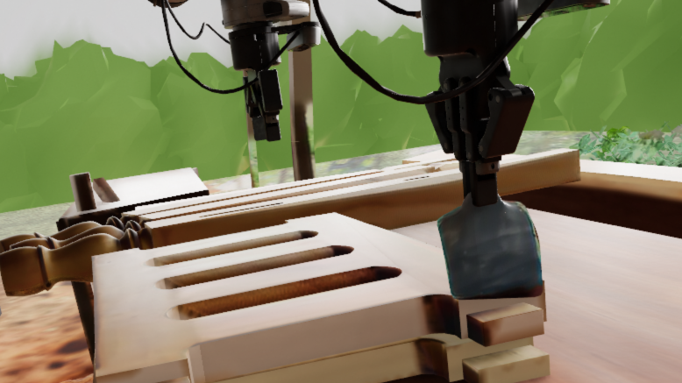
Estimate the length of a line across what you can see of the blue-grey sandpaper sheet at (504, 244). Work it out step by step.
True size ≈ 8.8 cm
Endpoints: (442, 248), (538, 242)
Size in pixels = √((538 - 442)² + (248 - 242)²) = 96 px
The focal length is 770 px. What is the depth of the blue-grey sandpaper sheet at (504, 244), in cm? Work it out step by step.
Depth = focal length · true size / size in pixels = 770 · 8.8 / 96 = 70.6 cm
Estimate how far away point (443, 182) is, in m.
1.427
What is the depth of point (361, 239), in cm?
99.9
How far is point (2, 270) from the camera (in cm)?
123.4
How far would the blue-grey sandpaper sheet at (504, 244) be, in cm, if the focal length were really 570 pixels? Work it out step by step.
Depth = focal length · true size / size in pixels = 570 · 8.8 / 96 = 52.2 cm
